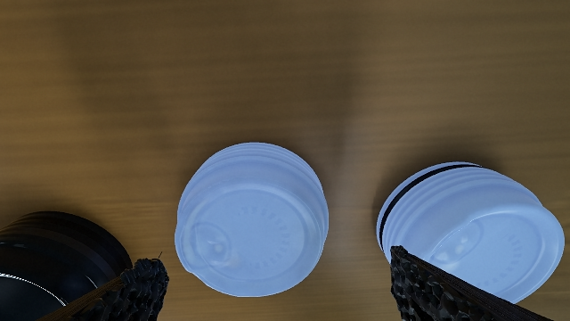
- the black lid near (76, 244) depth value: 12.6 cm
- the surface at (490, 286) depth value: 12.0 cm
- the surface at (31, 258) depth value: 11.3 cm
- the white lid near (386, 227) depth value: 13.2 cm
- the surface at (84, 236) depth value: 13.1 cm
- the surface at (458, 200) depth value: 10.6 cm
